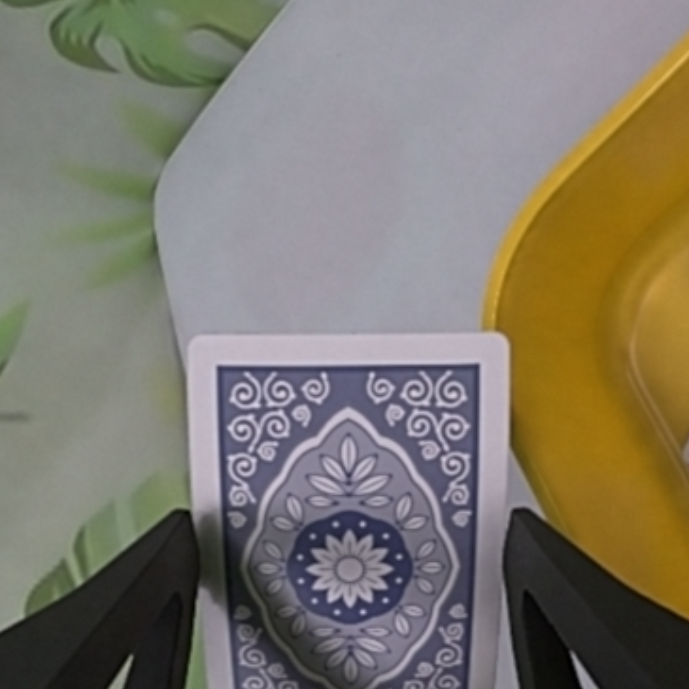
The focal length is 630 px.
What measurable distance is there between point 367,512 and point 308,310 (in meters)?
0.219

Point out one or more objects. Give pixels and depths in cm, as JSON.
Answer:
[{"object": "blue backed playing card", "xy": [331, 599], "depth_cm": 11.1}]

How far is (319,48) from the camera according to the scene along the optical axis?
12.19 inches

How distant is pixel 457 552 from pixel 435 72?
21.1cm

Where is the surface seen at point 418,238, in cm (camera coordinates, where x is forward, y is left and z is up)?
(26.5, -3.1, 4.5)

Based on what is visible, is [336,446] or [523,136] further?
[523,136]

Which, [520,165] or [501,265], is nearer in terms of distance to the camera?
[501,265]

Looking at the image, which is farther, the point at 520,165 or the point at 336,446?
the point at 520,165

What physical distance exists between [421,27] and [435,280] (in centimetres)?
11.5

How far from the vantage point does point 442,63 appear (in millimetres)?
249

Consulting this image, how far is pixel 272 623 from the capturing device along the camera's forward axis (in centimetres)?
11.2

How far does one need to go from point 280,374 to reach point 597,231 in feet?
0.360

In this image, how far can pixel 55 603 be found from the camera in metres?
0.069

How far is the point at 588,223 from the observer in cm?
16.5

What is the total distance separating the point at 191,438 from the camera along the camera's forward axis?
11.0cm

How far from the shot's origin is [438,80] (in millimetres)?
251

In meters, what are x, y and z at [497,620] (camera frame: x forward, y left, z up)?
(0.111, -0.029, -0.053)

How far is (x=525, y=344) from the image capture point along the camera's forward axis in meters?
0.173
